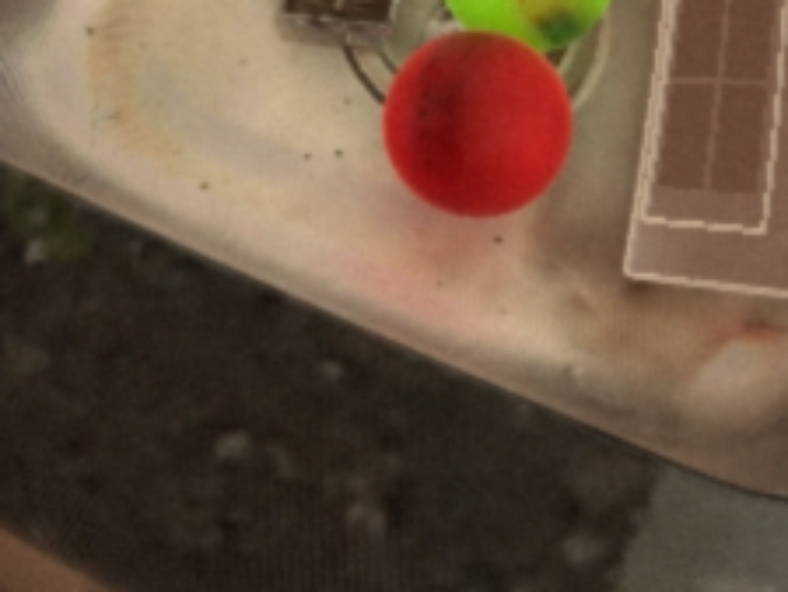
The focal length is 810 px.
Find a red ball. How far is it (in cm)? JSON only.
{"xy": [502, 96], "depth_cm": 25.9}
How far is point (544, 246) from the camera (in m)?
0.329
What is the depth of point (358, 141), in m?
0.328
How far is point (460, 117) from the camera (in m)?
0.259
